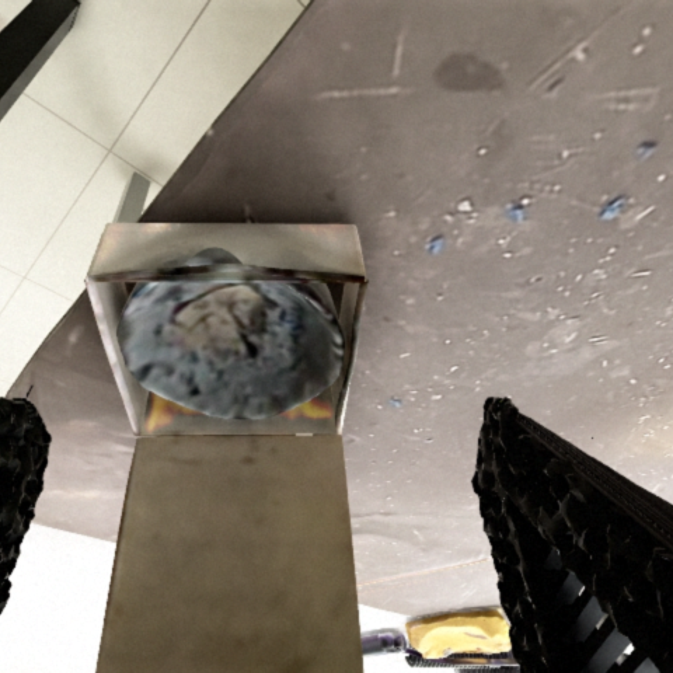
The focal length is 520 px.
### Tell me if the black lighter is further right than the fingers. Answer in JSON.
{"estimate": true}

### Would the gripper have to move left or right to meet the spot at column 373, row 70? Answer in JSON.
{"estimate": "right"}

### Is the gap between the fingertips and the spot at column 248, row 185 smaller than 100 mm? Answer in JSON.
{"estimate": true}

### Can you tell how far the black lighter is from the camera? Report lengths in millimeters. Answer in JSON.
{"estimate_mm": 355}

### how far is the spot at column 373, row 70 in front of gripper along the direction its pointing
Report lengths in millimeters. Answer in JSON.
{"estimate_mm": 23}

